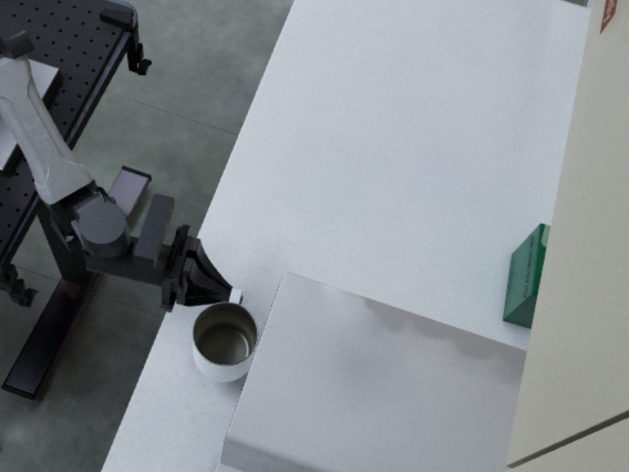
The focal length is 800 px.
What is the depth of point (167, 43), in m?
2.42
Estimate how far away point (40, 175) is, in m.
1.00
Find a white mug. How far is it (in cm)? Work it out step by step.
Position in the image: (225, 352)
Opposite edges: (194, 351), (256, 324)
Size in the image = sqrt((256 - 194)^2 + (351 - 324)^2) = 68 px
True size ≈ 8.6 cm
Depth = focal length * true size / size in the image = 800 * 8.6 / 68 = 101.2 cm
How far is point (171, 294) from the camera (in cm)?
105.7
